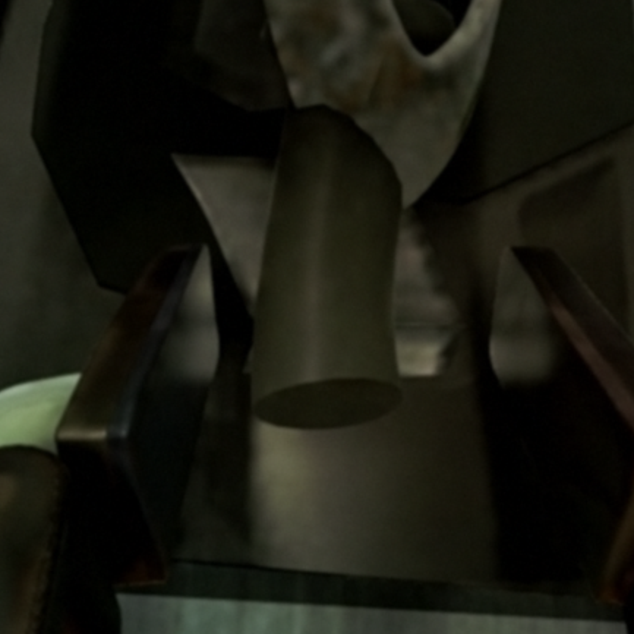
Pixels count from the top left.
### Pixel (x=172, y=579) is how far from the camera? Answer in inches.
roughly 37.6 inches

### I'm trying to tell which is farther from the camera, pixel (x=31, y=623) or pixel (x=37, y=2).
pixel (x=37, y=2)

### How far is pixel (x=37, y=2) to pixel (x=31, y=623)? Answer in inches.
roughly 5.2 inches

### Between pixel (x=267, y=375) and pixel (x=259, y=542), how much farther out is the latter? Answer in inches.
roughly 1.2 inches

